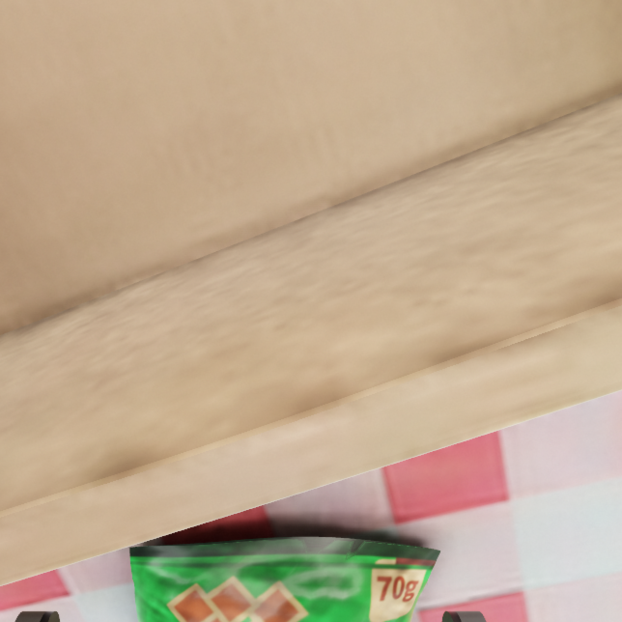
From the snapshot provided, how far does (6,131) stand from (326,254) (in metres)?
0.092

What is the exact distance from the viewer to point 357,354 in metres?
0.083

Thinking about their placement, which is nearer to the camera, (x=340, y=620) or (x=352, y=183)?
(x=352, y=183)

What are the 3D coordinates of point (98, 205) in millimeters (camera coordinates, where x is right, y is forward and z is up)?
(-58, 161, 28)

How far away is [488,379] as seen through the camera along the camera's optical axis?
2.85 inches

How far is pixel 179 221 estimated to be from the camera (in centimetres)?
16.4

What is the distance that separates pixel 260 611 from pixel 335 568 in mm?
28

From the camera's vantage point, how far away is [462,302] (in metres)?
0.086

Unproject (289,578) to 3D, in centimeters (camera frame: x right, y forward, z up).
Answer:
(-0.7, 18.9, -8.7)

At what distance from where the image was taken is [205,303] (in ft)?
0.421

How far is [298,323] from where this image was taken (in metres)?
0.101

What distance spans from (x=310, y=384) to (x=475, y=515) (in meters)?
0.153

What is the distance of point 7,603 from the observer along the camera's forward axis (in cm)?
20.9

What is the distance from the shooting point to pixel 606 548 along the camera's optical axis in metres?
0.217

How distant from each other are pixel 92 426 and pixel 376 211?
0.084 m

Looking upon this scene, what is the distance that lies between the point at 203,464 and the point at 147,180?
106mm

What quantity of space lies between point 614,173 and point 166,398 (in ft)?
0.277

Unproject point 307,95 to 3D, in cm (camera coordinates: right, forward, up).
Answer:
(-0.2, 15.6, 5.4)

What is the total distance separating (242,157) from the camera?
0.524 ft
